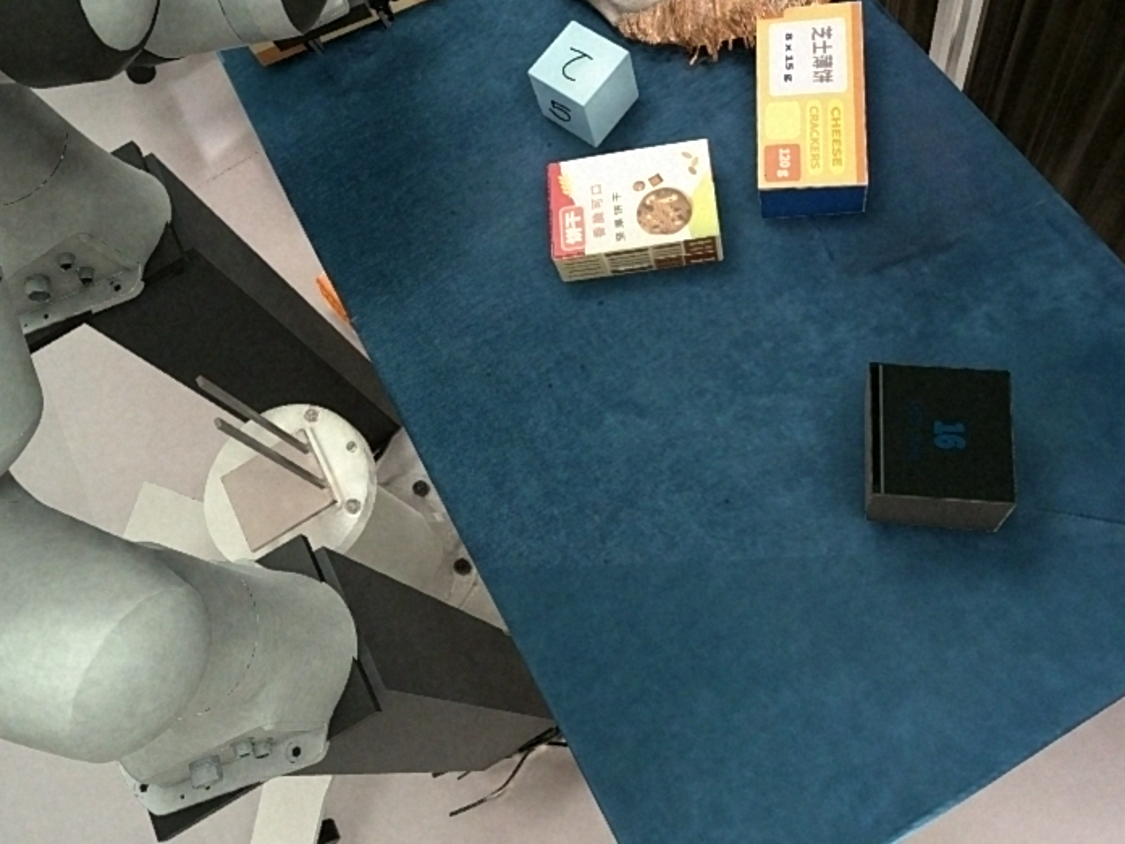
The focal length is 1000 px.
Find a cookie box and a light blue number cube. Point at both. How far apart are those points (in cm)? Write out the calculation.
Cookie box: at (636, 217), depth: about 88.7 cm
Light blue number cube: at (592, 65), depth: about 93.0 cm
Difference across the image: about 15.3 cm
Depth difference = 93.0 - 88.7 = 4.3 cm
Total distance = sqrt(difference across the image^2 + depth difference^2) = sqrt(15.3^2 + 4.3^2) = 15.9 cm
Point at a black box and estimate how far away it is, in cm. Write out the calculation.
Pixel: (949, 429)
Edge pixels: (940, 365), (940, 526)
Size in pixels = 526 - 365 = 161 px
True size: about 12.8 cm
Distance = focal length * true size / size in pixels = 1000 * 12.8 / 161 = 79.5 cm
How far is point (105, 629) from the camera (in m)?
0.476
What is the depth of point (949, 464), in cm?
72.4
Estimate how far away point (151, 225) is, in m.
1.011
